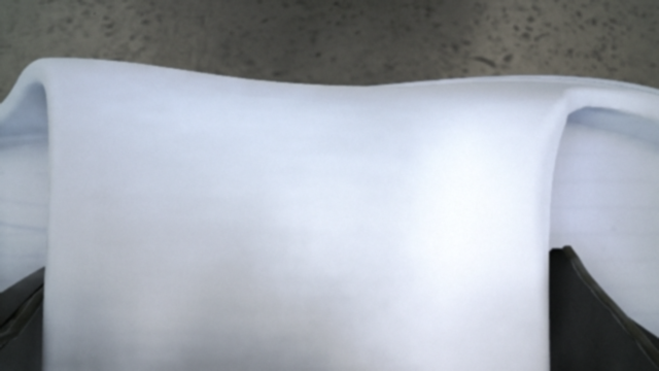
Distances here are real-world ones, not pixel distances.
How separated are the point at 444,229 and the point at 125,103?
48 mm

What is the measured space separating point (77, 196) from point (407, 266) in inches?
1.76

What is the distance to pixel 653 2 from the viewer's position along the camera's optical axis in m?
0.283

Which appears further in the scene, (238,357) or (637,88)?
(637,88)

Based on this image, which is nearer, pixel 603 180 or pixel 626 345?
pixel 626 345

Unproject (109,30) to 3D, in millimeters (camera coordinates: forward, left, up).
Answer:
(271, 85, 60)

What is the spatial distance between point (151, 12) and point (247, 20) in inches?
1.47

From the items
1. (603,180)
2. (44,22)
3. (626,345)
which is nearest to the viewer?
(626,345)

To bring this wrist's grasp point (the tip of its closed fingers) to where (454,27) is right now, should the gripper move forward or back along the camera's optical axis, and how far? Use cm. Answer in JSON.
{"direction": "forward", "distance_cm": 15.8}

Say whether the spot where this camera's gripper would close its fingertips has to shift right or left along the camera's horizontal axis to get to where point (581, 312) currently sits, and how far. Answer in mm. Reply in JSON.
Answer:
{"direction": "right", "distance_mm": 38}

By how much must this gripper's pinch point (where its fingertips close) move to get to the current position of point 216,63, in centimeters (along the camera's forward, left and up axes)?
(15.0, 4.1, 6.6)

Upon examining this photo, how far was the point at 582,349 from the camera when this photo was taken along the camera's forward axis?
9.9cm

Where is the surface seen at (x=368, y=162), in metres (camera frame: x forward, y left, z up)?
(0.099, -0.005, 0.003)

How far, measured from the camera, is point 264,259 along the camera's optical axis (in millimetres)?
93

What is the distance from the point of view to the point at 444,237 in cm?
9.9

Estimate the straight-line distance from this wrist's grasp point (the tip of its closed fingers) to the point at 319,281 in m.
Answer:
0.026

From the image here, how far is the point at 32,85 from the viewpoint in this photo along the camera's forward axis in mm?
112

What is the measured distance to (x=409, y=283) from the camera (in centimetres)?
9.6

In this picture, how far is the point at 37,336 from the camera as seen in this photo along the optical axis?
0.296 feet

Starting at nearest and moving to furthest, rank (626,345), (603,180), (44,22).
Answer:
1. (626,345)
2. (603,180)
3. (44,22)

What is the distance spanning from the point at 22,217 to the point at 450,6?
0.642 ft

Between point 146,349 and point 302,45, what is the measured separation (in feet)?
0.650

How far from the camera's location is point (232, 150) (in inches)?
3.80

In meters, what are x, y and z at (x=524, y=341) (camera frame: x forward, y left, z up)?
(0.100, -0.028, -0.022)

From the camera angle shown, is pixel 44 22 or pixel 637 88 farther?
pixel 44 22

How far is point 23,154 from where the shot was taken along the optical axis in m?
0.134

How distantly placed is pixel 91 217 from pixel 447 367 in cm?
5.2
